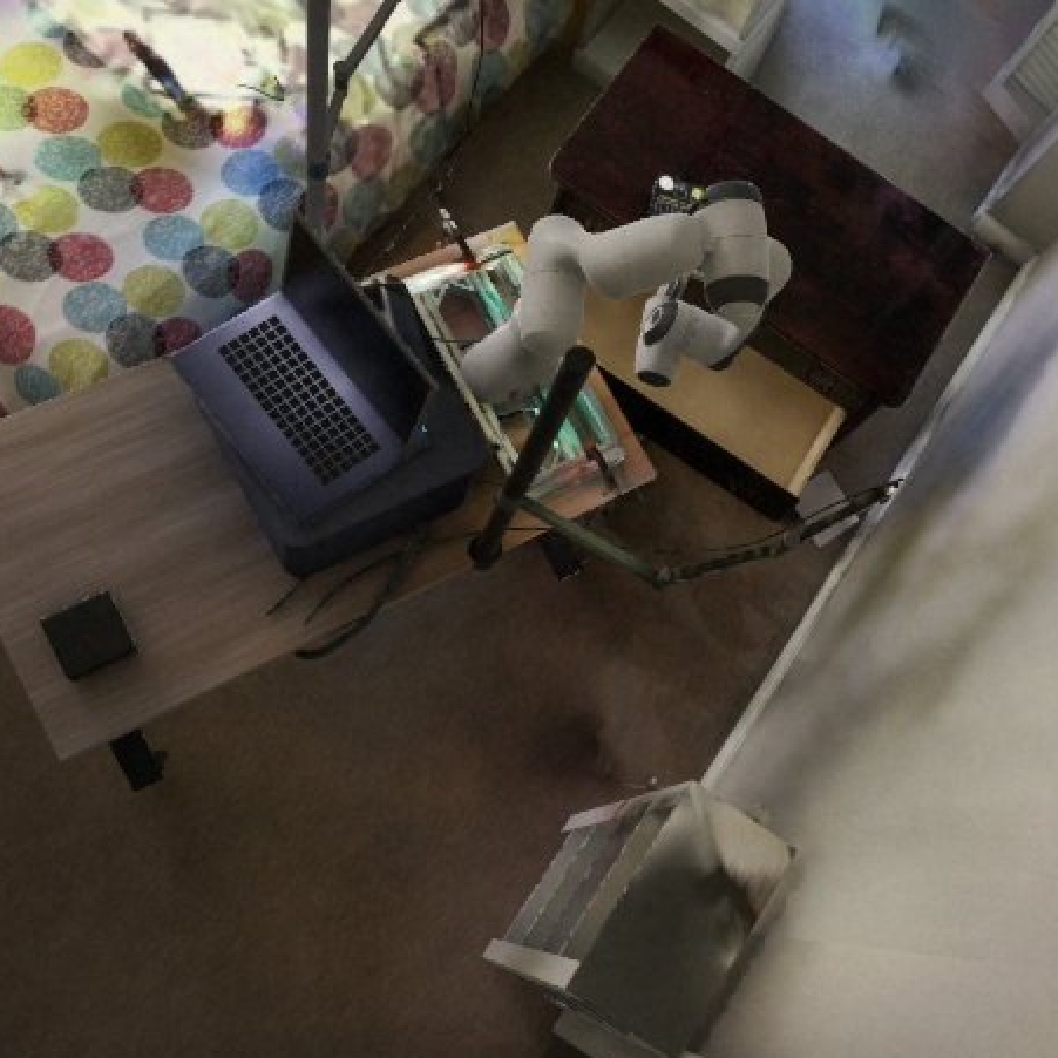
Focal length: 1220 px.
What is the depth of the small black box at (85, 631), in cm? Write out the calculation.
Physical size ≈ 12.7 cm
Opposite edges: (73, 603), (104, 670)
Size in pixels = √((104 - 73)² + (670 - 603)²) = 74 px
Depth = focal length · physical size / size in pixels = 1220 · 12.7 / 74 = 209.4 cm
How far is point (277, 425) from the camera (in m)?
2.04
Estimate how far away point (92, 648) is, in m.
2.06
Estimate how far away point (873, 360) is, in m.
2.63
